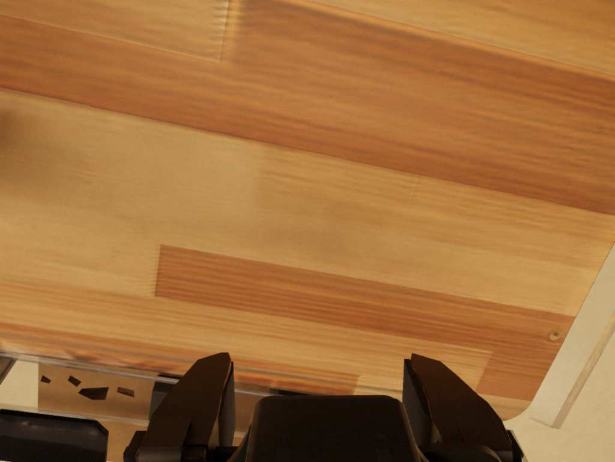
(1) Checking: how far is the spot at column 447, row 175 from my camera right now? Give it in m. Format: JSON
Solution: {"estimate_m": 0.251}
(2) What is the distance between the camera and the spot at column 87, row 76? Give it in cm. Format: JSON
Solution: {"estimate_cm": 22.3}
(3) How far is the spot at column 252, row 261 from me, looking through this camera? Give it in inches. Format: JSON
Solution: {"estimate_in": 10.5}
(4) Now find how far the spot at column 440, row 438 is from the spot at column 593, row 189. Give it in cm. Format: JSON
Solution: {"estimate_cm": 18.1}
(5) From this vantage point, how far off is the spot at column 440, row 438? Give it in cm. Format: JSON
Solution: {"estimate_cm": 12.8}
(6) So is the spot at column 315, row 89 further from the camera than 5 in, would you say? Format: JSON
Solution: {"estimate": true}
